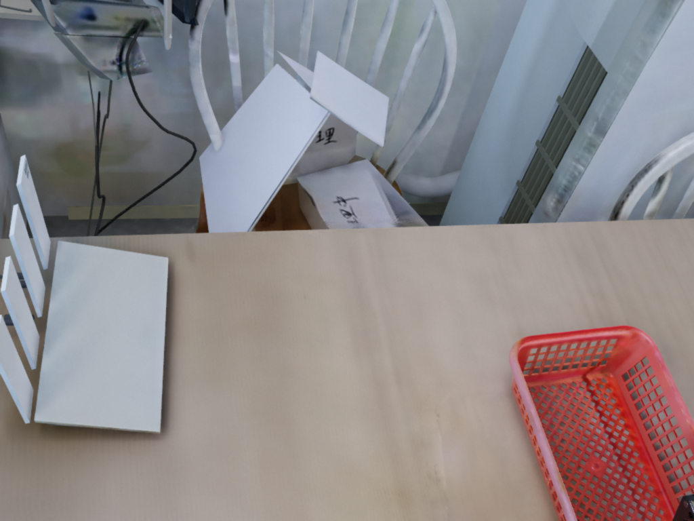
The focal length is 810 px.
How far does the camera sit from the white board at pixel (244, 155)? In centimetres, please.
133.0cm.
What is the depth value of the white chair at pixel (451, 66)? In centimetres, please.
133.2cm.
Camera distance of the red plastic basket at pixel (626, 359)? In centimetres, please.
97.7cm.
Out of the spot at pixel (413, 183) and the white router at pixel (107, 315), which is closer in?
The white router at pixel (107, 315).
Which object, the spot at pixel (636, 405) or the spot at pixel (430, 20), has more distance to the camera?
The spot at pixel (430, 20).
